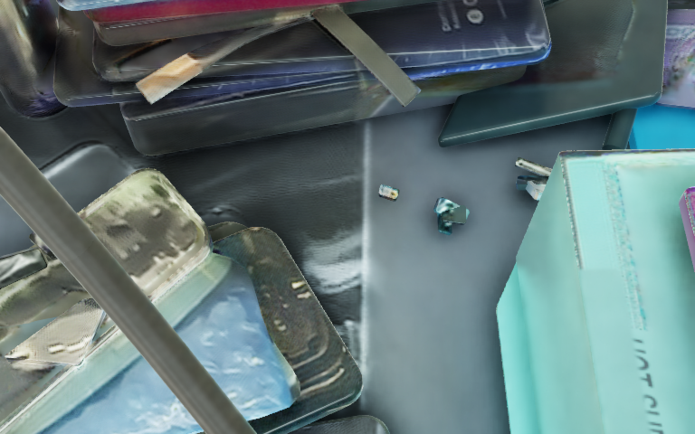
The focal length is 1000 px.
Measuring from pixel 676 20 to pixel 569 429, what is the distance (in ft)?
0.663

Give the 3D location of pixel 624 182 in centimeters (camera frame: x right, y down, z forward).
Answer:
(8.0, -1.0, 28.6)

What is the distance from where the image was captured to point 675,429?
0.827ft

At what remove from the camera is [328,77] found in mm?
370

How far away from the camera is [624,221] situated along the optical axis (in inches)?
11.01

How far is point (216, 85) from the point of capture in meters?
0.367

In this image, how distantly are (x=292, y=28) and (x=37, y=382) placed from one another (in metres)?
0.153

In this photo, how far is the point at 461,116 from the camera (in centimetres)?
39.3

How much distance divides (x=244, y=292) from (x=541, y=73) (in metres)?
0.150

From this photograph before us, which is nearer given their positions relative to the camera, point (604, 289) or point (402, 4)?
point (604, 289)

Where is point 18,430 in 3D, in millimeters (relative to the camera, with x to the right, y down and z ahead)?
(-103, 67, 312)

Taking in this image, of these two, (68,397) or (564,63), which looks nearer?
(68,397)

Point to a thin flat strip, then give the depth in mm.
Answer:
[332, 19], 360 mm

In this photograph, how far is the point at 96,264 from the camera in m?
0.106

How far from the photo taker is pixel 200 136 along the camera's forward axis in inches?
15.25

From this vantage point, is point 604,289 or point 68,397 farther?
point 68,397

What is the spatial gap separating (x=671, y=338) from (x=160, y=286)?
16.4cm

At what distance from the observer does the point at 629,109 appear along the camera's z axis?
0.386m
